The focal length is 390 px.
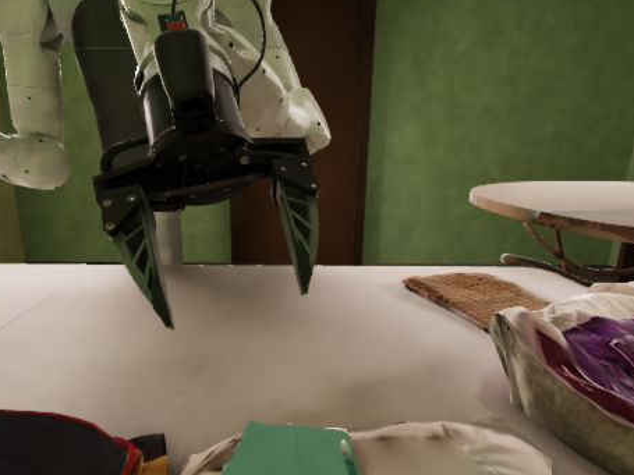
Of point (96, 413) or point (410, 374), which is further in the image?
point (410, 374)

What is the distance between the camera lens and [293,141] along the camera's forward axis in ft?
0.912

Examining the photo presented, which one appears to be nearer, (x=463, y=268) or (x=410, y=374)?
(x=410, y=374)

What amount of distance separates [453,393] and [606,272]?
640mm

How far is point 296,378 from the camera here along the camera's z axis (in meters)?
0.399

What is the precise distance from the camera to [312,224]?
0.248m

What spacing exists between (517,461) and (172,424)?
0.261 m

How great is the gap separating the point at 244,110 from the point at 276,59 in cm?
28.8

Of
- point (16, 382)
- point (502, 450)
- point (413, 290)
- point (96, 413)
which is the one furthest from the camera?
point (413, 290)

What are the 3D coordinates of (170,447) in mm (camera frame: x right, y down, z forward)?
(-117, 166, 295)

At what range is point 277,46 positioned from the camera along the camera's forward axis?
0.653 metres

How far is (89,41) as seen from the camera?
64.7 cm

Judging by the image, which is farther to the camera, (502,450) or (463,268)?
(463,268)

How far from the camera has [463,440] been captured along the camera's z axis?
0.957 feet

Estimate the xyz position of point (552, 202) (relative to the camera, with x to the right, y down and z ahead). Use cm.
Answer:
(59.7, -8.8, 108.5)

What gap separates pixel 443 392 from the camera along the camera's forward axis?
0.392 metres

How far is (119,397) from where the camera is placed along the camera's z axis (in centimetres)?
34.9

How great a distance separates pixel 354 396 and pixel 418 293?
0.297 meters

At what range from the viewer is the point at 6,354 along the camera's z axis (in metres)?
0.407

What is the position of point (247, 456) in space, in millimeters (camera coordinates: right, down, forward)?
(-46, 139, 242)

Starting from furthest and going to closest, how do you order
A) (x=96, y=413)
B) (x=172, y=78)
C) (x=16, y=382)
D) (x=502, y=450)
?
1. (x=16, y=382)
2. (x=96, y=413)
3. (x=502, y=450)
4. (x=172, y=78)

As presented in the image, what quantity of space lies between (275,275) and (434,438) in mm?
460

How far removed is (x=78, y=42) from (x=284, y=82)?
37.7 cm
